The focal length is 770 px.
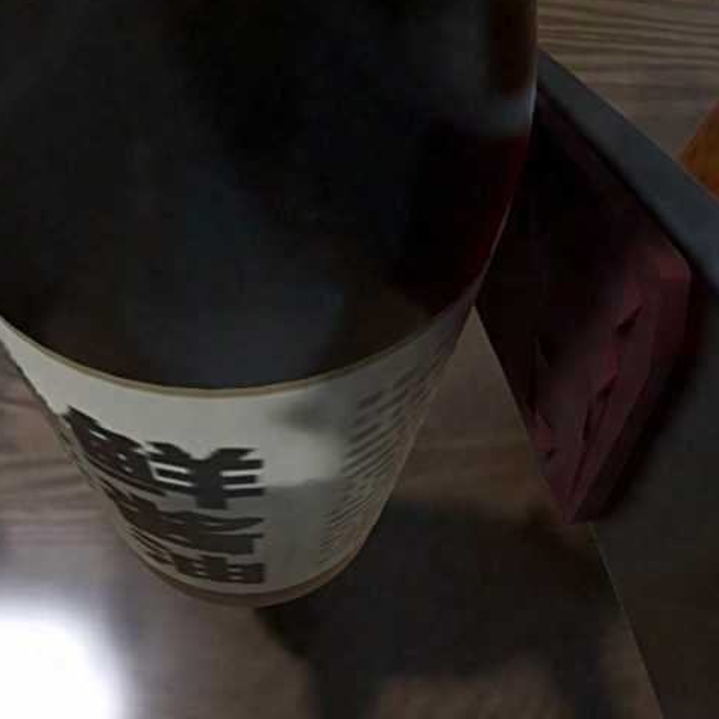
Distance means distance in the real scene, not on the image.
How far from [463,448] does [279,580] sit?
11.4 centimetres

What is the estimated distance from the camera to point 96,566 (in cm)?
17.6

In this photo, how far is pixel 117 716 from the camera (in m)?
0.159

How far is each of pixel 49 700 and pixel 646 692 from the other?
14.3 centimetres

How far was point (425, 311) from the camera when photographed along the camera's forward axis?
4.6 centimetres

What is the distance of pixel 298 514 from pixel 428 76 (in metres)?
0.047

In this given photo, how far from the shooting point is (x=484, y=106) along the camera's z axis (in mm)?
36

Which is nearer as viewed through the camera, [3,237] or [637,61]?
[3,237]

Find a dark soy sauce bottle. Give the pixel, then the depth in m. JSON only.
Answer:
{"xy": [319, 185], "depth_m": 0.033}

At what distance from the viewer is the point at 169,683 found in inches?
6.49

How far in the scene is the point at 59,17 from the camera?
0.083 feet

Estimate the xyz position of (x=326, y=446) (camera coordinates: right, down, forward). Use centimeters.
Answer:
(-0.2, 0.6, 5.6)

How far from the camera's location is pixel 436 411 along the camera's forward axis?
207 millimetres

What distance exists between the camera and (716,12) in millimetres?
322

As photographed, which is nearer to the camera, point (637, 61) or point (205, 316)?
point (205, 316)

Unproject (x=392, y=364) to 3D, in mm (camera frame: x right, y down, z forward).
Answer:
(2, 0, 49)

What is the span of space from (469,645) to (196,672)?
64 mm
